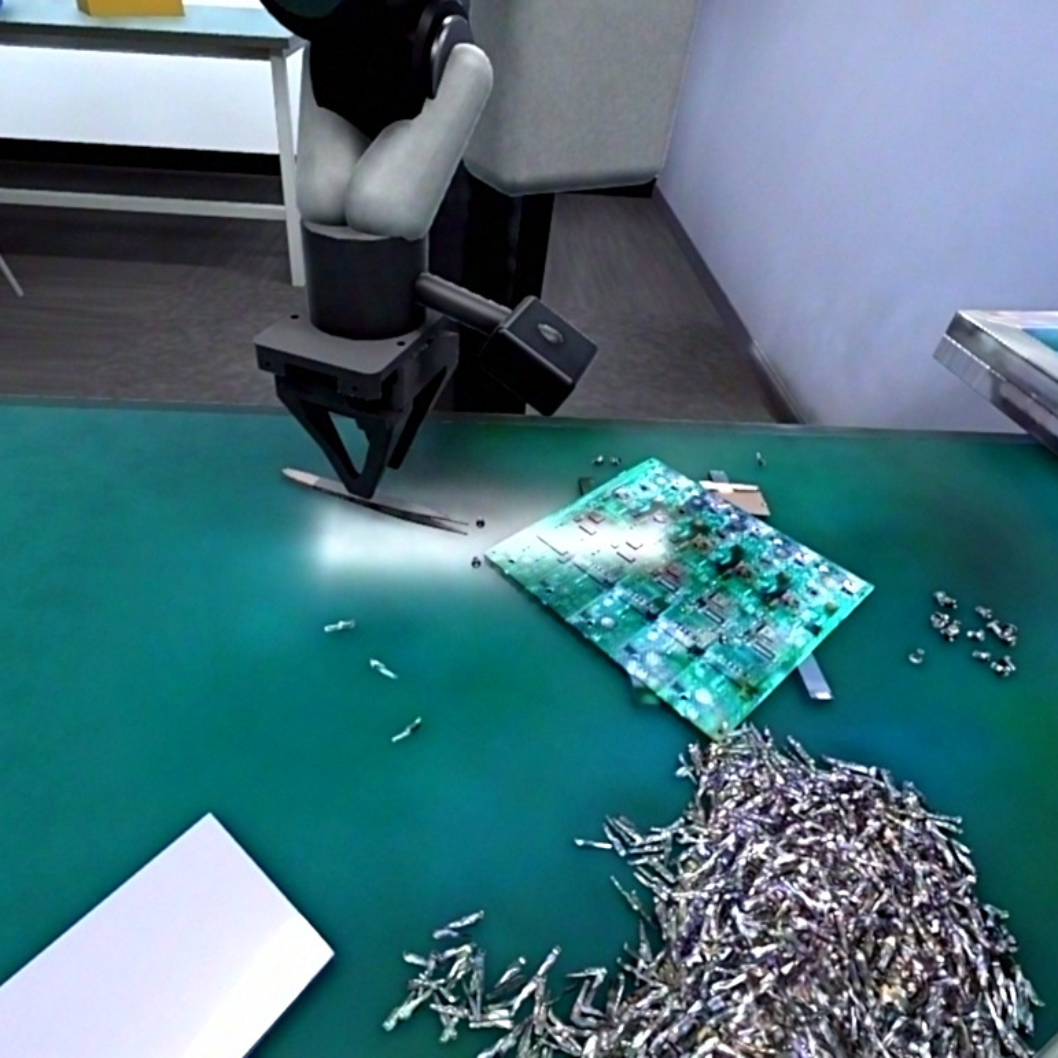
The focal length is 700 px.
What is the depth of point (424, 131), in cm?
27.8
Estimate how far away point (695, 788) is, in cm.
28.5
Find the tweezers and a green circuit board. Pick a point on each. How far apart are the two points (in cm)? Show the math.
Tweezers: pixel (401, 511), depth ≈ 40.0 cm
Green circuit board: pixel (592, 549), depth ≈ 38.4 cm
Offset in the image plane ≈ 10.8 cm
Depth offset = 40.0 − 38.4 = 1.6 cm
Distance = √(offset in the image plane² + depth offset²) = √(10.8² + 1.6²) = 10.9 cm
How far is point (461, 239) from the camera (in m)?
0.720
